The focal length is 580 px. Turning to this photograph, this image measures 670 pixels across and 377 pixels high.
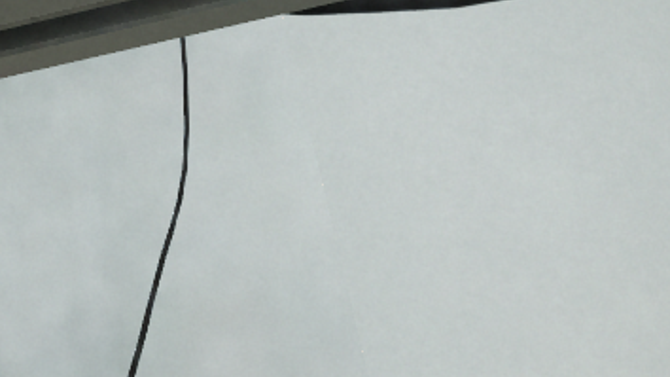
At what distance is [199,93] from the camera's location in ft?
3.602

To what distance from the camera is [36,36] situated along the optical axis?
0.301 feet

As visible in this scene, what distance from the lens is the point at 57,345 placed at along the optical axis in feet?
2.961

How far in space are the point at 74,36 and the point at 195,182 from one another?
953mm

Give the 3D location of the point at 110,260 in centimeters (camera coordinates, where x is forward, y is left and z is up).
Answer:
(96.2, 38.9, -12.5)

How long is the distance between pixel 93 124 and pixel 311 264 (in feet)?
1.657

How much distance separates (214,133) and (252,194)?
145 millimetres

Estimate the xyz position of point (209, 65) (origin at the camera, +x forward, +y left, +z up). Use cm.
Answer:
(112.5, 25.2, 24.4)

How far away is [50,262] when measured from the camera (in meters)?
0.959

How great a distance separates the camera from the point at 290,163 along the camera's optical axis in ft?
3.401

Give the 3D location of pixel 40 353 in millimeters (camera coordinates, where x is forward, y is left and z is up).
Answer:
(897, 482, -271)

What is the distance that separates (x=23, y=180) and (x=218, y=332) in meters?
0.479

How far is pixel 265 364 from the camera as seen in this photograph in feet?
2.946

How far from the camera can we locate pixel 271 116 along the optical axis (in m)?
1.076

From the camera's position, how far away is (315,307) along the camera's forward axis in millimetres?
934

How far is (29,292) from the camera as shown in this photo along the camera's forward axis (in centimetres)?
93.7
